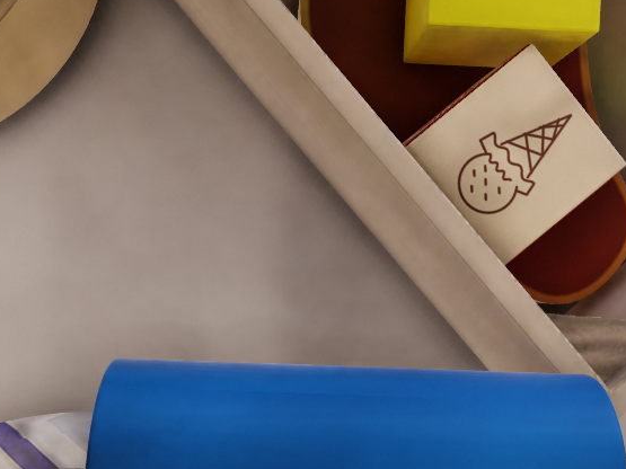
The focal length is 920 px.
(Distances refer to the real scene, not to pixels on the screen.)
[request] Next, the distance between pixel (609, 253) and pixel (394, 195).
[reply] 6.3 centimetres
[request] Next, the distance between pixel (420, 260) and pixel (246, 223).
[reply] 4.4 centimetres
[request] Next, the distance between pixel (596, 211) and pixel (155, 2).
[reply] 10.4 centimetres
